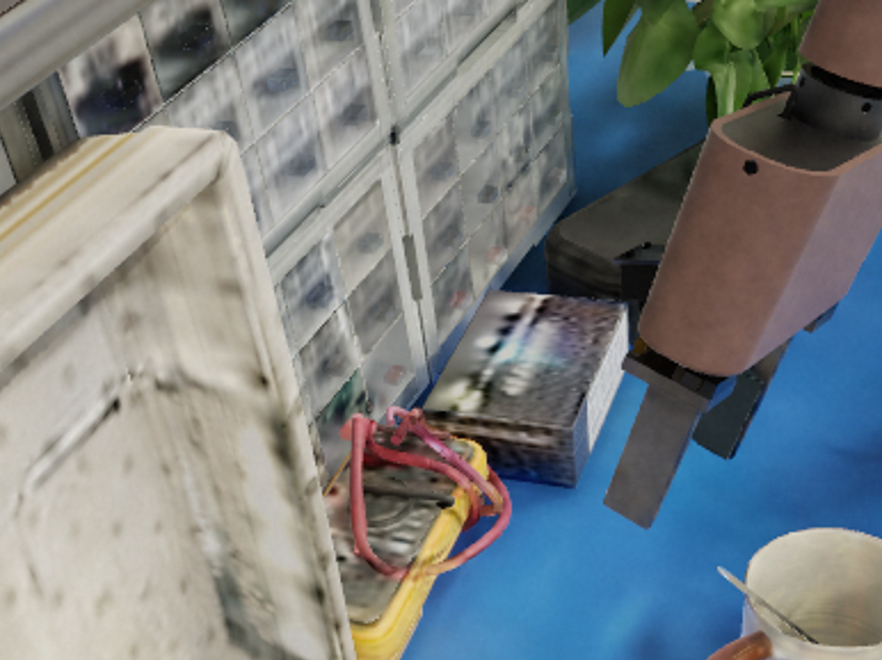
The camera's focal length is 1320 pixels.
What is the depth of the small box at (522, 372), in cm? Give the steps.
Physical size ≈ 11.0 cm
Endpoints: (457, 345), (609, 409)
Apparent size = √((609 - 457)² + (409 - 345)²) = 165 px
Depth = focal length × physical size / apparent size = 1320 × 11.0 / 165 = 88.0 cm
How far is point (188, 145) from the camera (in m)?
0.53
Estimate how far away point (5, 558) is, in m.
0.58
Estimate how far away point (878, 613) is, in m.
0.67
